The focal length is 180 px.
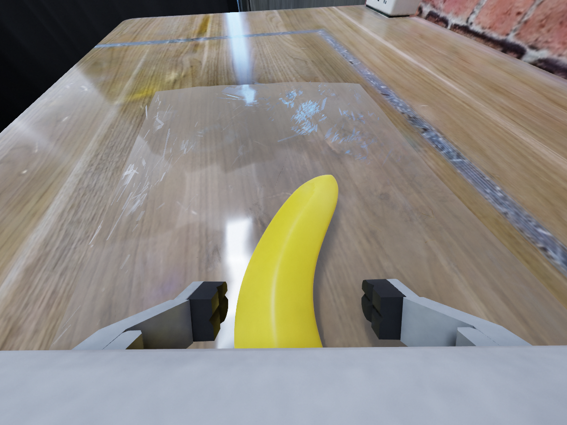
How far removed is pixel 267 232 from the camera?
4.12 inches

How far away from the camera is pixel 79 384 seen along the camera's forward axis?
3.0 cm

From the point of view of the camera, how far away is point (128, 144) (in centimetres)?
19.8

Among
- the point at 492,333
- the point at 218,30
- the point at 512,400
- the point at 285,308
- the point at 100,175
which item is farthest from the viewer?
the point at 218,30

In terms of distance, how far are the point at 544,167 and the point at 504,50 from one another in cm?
33.9

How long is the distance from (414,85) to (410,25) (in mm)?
310

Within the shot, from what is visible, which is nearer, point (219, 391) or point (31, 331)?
point (219, 391)

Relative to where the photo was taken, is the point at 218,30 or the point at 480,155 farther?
the point at 218,30

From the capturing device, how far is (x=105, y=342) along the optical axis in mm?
49

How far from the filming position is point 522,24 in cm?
29.4

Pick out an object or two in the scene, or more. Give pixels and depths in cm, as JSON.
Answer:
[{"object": "yellow banana", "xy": [286, 317], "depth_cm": 7.2}]

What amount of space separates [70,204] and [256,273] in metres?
0.180

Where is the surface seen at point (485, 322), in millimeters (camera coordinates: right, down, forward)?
(59, 32, 51)

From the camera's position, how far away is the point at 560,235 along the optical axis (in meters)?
0.125

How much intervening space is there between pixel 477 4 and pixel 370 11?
24.4 cm

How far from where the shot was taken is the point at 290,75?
0.922 feet

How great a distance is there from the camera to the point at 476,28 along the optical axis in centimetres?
35.8

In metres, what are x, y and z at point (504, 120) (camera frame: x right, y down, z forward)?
(0.254, -0.104, 0.203)
